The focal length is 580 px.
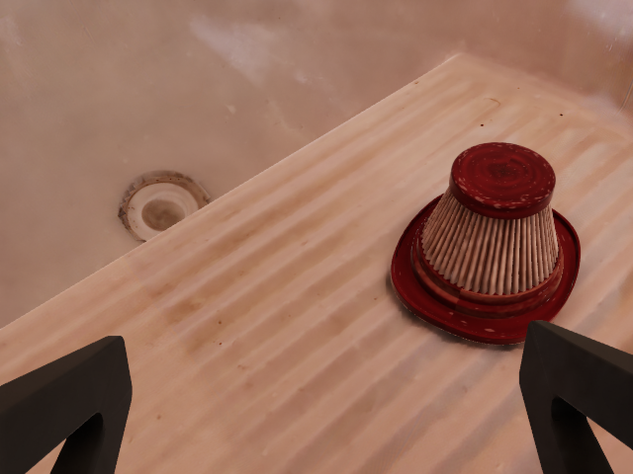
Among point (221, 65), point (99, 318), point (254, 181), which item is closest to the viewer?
point (99, 318)

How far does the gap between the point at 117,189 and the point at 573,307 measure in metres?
0.379

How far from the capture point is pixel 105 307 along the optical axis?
1.039ft

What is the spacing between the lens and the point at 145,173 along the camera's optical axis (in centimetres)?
52.1

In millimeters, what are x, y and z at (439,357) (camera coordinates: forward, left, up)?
(282, -60, -59)

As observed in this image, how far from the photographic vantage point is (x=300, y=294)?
1.028ft

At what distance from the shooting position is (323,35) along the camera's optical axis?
54.2cm

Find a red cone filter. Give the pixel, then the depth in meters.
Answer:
[491, 230], 0.269 meters

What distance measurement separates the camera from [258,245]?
1.118ft

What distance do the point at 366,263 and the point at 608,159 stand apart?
7.00 inches

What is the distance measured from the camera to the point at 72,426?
0.086 m

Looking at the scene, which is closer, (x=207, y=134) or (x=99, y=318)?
(x=99, y=318)

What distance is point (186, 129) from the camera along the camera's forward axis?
0.543 meters

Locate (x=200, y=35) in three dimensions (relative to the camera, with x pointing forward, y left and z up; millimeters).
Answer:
(545, 109, 190)

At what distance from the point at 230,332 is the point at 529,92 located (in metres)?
0.286

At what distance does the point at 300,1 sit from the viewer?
0.538 m

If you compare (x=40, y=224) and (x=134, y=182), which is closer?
(x=40, y=224)

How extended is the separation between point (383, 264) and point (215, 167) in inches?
10.41
